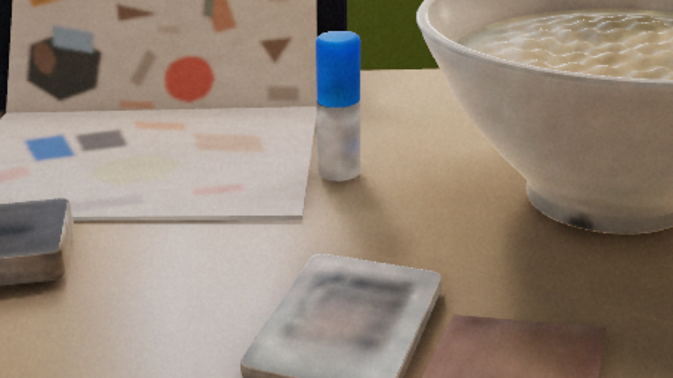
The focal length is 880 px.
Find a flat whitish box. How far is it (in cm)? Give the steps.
Location: (377, 331)
Endpoints: (273, 311), (417, 344)
Size in pixels = √((417 − 273)² + (344 − 311)²) = 148 px
Real size ≈ 6.3 cm
Distance = focal length × real size / size in pixels = 880 × 6.3 / 148 = 37.5 cm
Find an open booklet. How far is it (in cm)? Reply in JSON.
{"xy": [161, 3], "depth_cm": 61.4}
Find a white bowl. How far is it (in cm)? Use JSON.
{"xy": [613, 136], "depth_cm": 36.1}
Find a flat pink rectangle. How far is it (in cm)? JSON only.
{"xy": [467, 368], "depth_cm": 34.9}
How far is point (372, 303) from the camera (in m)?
0.380
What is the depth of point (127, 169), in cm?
52.6
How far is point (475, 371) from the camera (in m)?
0.348
